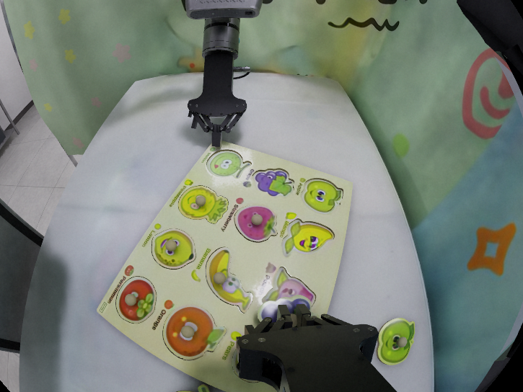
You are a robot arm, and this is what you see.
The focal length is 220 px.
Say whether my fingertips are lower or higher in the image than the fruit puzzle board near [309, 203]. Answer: Lower.
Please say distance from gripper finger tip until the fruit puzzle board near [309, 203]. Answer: 14.8 centimeters.
